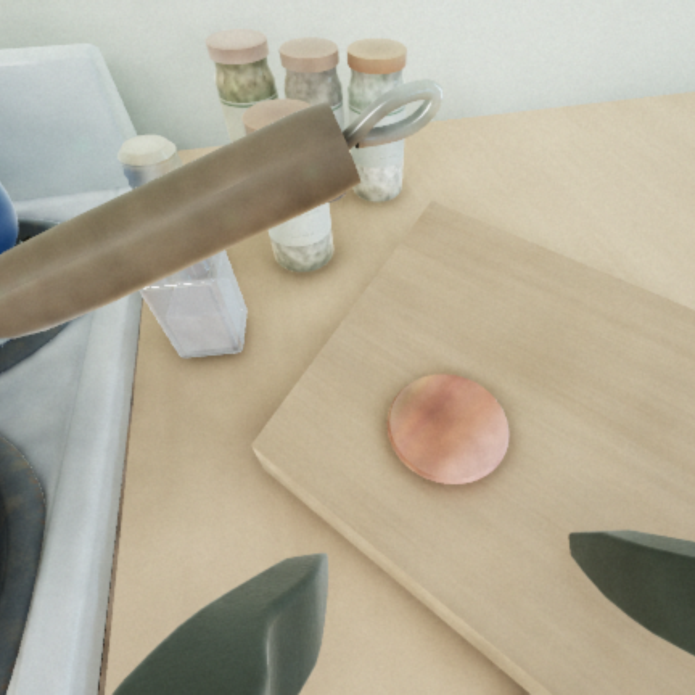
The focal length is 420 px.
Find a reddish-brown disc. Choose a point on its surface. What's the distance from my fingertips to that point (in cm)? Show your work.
Where the fingertips would meet: pixel (454, 554), depth ≈ 13.5 cm
Reddish-brown disc: pixel (428, 440), depth ≈ 20.6 cm
Ahead = object depth − fingertip depth = 20.6 − 13.5 = 7.1 cm
Right of the fingertips ≈ -0.1 cm
Down from the fingertips ≈ -2.1 cm
Total distance = √(ahead² + right² + down²) = √(7.1² + (-0.1)² + (-2.1)²) = 7.4 cm
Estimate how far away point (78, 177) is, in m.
0.380
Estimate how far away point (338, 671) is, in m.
0.179
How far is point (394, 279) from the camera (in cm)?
28.6
